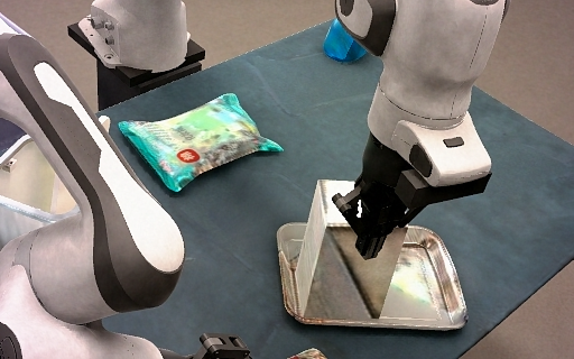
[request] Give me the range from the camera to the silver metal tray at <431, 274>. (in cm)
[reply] 122.0
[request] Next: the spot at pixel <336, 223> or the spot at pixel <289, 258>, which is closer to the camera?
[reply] spot at pixel <336, 223>
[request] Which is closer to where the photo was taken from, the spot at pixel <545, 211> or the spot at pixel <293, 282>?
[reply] spot at pixel <293, 282>
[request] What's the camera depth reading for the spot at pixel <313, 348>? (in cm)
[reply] 107.7
